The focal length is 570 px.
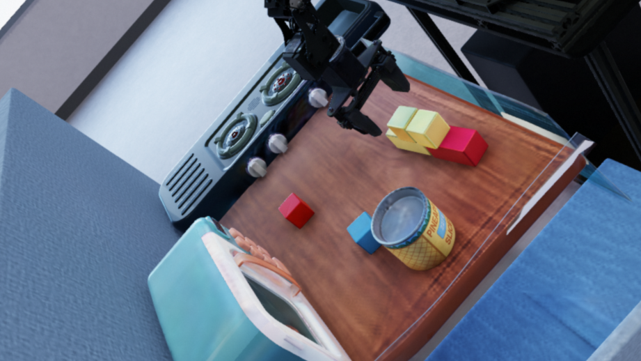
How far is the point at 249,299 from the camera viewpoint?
48.7 centimetres

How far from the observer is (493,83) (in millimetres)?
1119

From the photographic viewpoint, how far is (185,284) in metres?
0.556

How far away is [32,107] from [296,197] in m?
0.463

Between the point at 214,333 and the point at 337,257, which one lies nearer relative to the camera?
the point at 214,333

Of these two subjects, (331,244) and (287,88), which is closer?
(331,244)

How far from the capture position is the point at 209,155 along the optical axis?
3.077ft

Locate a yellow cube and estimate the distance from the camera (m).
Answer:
(431,126), 0.604 m

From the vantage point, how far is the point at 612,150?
44.00 inches

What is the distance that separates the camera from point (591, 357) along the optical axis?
0.326 meters

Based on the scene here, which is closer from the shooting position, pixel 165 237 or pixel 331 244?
pixel 331 244

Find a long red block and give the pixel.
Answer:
(455,142)

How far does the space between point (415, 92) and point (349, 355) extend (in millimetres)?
352

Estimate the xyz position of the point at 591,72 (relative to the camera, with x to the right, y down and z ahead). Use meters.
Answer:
(0.499, -0.198, 1.055)

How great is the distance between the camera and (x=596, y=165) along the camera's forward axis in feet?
3.685

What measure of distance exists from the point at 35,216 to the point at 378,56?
39.5 cm

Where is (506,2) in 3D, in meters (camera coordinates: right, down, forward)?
(0.232, -0.222, 0.715)

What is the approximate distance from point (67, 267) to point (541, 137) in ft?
1.573

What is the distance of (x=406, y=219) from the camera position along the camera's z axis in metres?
0.562
